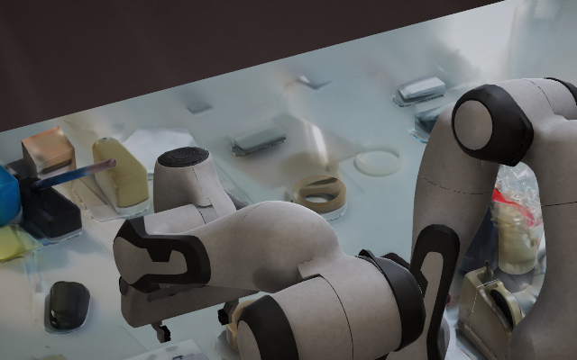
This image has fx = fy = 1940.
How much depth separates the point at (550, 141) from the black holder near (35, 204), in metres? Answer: 0.84 meters farther.
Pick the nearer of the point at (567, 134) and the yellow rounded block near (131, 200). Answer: The point at (567, 134), by the look of it.
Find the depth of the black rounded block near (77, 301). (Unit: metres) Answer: It's about 3.24 meters away.
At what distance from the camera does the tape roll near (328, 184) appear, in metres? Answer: 3.49 meters.
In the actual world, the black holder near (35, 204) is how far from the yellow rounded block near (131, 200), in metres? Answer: Close to 0.17 meters.
